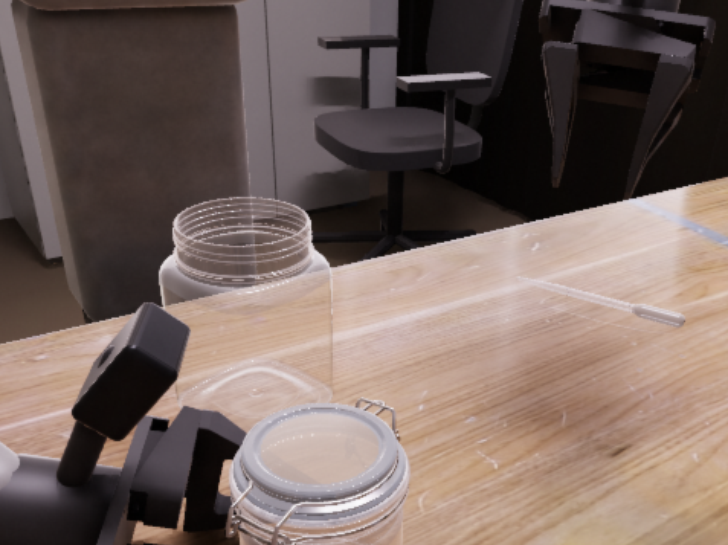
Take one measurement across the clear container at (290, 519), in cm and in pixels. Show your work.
True size ≈ 8.0 cm
Opposite edges: (227, 515), (402, 528)
Apparent size = sqrt((402 - 227)^2 + (528 - 515)^2) = 175 px
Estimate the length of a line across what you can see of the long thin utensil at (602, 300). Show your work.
True size ≈ 15.2 cm
Opposite edges: (517, 277), (683, 322)
Apparent size = sqrt((683 - 517)^2 + (322 - 277)^2) = 172 px
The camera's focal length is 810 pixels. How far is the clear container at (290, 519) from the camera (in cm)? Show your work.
Distance from the camera = focal length * true size / apparent size = 810 * 8.0 / 175 = 37.0 cm
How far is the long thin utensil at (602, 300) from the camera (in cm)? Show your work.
Distance from the camera = focal length * true size / apparent size = 810 * 15.2 / 172 = 71.6 cm
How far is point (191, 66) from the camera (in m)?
0.692
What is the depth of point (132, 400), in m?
0.312
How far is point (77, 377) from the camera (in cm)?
55.7
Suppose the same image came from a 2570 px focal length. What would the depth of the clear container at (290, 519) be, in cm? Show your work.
Distance from the camera = focal length * true size / apparent size = 2570 * 8.0 / 175 = 117.5 cm
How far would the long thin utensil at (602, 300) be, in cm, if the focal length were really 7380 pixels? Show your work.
Distance from the camera = focal length * true size / apparent size = 7380 * 15.2 / 172 = 652.2 cm
